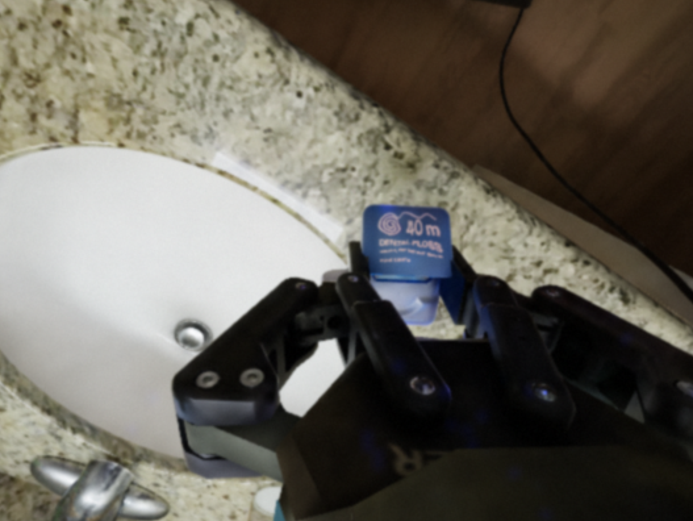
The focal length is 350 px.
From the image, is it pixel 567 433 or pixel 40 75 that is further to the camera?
pixel 40 75

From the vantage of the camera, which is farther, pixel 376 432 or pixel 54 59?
pixel 54 59

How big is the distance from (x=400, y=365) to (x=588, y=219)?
4.322 ft

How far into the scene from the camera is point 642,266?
465 mm

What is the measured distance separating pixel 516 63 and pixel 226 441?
3.773 feet

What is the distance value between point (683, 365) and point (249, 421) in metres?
0.107

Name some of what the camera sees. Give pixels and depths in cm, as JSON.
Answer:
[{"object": "metal tap", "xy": [88, 490], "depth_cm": 29.5}]

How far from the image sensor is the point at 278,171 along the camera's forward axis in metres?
0.251

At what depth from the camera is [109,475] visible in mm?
303

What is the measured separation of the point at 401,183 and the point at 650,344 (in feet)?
0.592

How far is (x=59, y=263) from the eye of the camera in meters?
0.398

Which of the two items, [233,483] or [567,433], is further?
[233,483]

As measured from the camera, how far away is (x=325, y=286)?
0.131m

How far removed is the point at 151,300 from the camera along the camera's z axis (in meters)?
0.475

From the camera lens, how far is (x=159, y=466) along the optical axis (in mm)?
398

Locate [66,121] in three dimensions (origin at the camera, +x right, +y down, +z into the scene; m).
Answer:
(-0.195, -0.097, 0.235)

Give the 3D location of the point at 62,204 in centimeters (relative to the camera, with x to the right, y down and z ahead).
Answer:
(-29.9, -5.9, 35.7)

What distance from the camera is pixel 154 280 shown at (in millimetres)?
458
